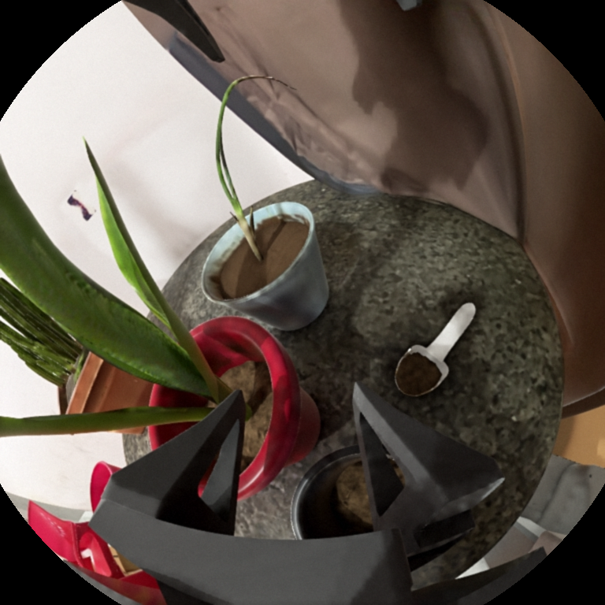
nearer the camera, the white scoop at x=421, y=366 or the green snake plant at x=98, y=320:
the green snake plant
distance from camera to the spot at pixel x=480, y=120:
15.0 centimeters
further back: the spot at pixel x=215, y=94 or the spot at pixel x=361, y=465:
the spot at pixel x=215, y=94
